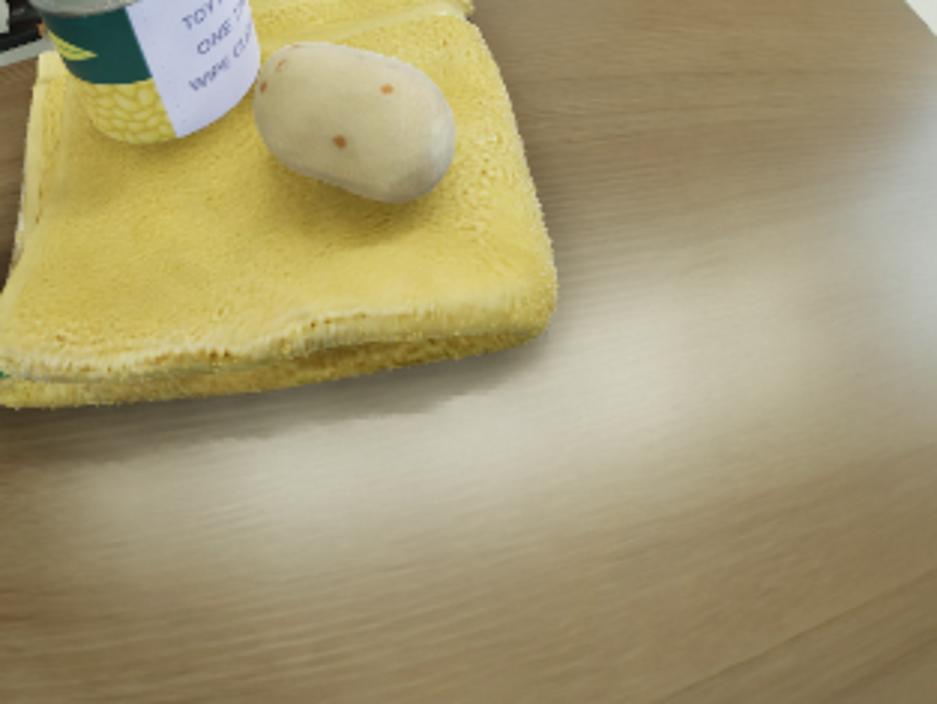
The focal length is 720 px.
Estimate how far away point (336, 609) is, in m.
0.166
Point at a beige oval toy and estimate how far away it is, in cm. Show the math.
Pixel: (357, 115)
Edge pixels: (332, 185), (376, 54)
Span in pixels = √((376 − 332)² + (185 − 54)²) = 138 px
Actual span ≈ 3.5 cm
Depth = focal length × actual span ÷ span in pixels = 720 × 3.5 ÷ 138 = 18.3 cm
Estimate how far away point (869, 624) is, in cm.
16.8
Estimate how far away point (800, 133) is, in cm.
26.2
